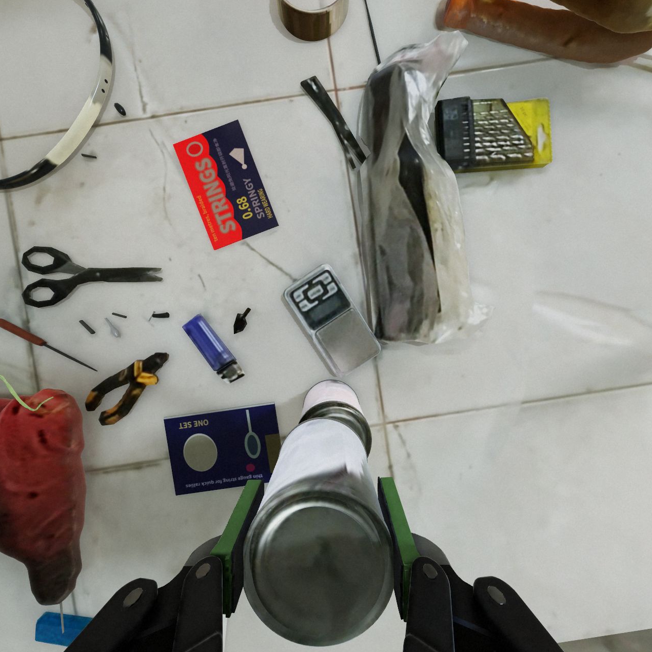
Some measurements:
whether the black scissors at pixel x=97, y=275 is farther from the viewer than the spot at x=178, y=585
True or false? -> true
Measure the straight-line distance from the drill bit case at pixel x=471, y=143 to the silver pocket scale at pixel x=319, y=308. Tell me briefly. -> The distance is about 0.248 m.
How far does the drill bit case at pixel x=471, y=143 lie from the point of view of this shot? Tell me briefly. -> It's about 0.218 m away.
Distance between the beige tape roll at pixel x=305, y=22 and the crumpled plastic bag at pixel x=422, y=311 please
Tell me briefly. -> Around 0.338 m.
